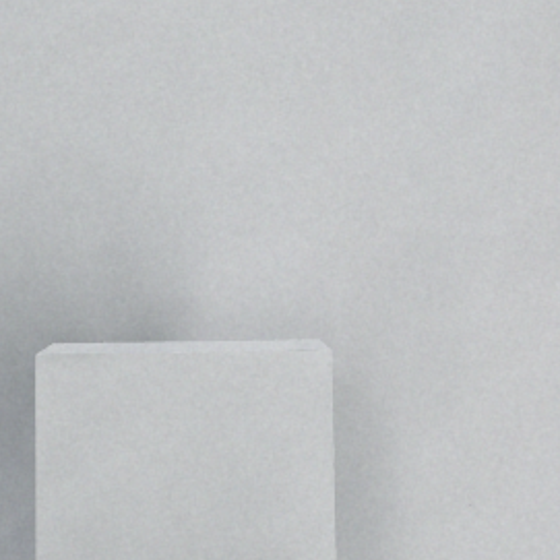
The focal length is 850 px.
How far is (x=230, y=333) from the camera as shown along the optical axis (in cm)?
21.1

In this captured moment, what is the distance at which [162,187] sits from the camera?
0.648ft

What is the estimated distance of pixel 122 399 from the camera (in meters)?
0.156

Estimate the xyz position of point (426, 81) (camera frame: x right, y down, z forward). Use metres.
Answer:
(0.033, -0.045, 0.190)

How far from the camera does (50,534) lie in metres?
0.156

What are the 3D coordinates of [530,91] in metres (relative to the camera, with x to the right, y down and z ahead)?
(0.056, -0.043, 0.192)

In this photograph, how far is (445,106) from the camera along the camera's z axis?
0.192 metres

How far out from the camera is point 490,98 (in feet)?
0.630

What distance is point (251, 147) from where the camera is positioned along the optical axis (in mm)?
195

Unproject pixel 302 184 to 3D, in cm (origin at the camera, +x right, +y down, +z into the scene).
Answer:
(0.5, -2.3, 19.8)

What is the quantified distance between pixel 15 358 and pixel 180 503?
0.248 ft

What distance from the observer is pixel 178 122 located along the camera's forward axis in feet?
0.632

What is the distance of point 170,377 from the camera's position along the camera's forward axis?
15.7cm
